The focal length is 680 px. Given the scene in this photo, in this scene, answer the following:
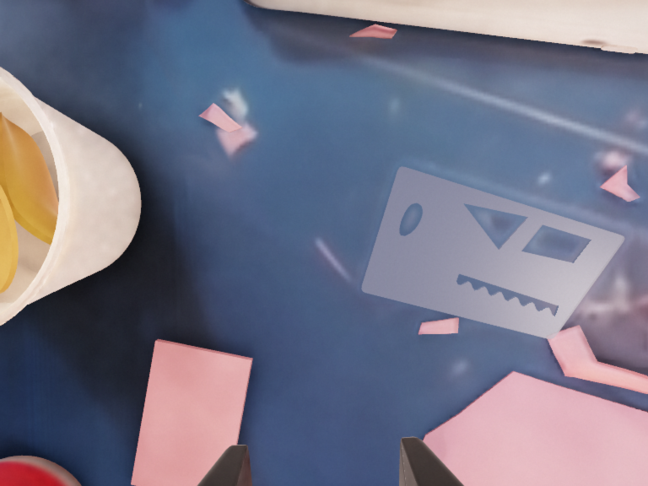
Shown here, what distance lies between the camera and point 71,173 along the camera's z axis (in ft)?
0.571

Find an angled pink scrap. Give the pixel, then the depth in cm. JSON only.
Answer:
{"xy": [562, 345], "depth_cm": 23.2}

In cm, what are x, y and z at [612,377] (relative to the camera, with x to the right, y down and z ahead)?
(9.6, 4.5, 22.8)

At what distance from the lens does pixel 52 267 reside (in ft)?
0.551

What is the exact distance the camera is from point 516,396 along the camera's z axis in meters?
0.235

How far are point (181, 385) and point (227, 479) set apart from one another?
155mm

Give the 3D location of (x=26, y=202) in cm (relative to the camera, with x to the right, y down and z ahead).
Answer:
(-9.0, -1.2, 20.7)

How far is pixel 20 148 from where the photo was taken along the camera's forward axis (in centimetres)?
21.7

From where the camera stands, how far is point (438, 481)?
9.0 centimetres

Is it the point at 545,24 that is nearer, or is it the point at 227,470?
the point at 227,470

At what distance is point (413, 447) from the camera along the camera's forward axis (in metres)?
0.102

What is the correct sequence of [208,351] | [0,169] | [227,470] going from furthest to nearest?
[208,351]
[0,169]
[227,470]

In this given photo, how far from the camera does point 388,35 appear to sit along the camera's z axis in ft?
0.757

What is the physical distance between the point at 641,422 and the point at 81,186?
0.642 ft

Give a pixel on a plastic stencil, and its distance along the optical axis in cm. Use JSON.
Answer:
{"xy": [422, 270], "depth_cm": 23.4}

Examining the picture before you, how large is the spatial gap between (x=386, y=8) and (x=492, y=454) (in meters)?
0.155

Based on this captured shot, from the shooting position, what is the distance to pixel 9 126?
0.214 metres

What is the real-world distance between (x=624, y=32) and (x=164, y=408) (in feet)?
0.653

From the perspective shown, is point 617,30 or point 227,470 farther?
point 617,30
